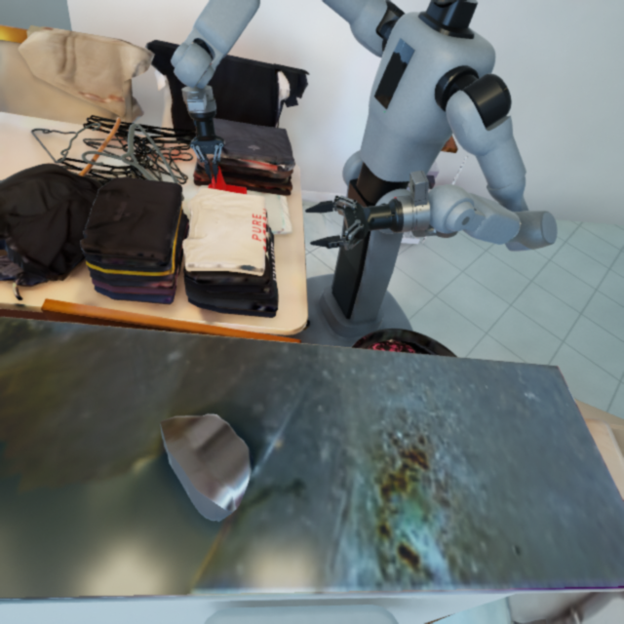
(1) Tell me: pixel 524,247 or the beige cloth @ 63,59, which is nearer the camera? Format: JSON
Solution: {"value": "pixel 524,247"}
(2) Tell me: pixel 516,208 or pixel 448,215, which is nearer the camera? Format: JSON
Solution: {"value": "pixel 448,215"}
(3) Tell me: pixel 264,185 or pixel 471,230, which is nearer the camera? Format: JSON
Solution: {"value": "pixel 471,230"}
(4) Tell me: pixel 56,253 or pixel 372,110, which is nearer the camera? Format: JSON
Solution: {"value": "pixel 56,253"}
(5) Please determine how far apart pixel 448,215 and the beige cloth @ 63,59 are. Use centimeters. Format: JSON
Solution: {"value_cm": 138.4}
